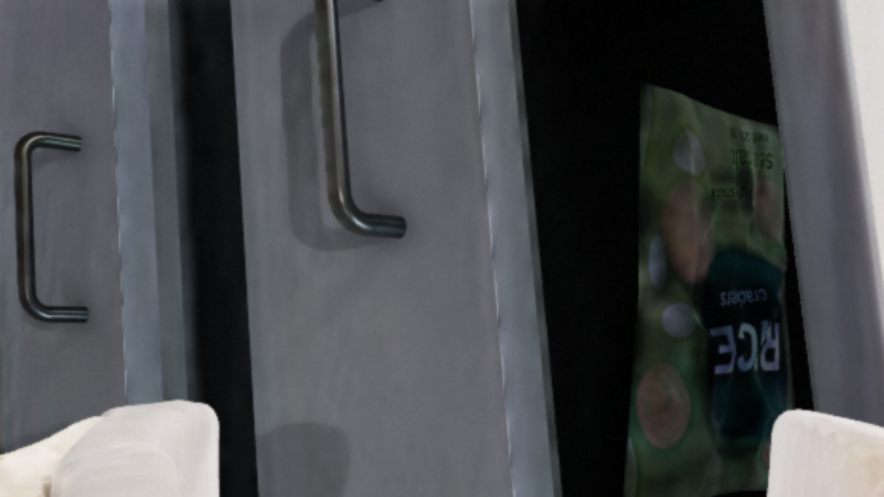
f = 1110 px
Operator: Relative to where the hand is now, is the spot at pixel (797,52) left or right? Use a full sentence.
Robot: Horizontally, the spot at pixel (797,52) is offset from the gripper to the right.
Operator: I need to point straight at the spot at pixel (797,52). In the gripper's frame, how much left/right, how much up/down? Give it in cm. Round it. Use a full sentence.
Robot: The alignment correction needed for the spot at pixel (797,52) in the gripper's frame is 7 cm right and 6 cm up.
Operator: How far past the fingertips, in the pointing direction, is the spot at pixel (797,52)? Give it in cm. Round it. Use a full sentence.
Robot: The remaining forward travel before the fingers are even with the spot at pixel (797,52) is 12 cm.
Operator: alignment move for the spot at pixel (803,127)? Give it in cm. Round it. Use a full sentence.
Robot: To point right at the spot at pixel (803,127), I need to shift 7 cm right and 4 cm up.
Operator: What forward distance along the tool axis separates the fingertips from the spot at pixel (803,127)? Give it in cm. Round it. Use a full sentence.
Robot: The forward offset of the spot at pixel (803,127) from the gripper's fingertips along the approach axis is 12 cm.
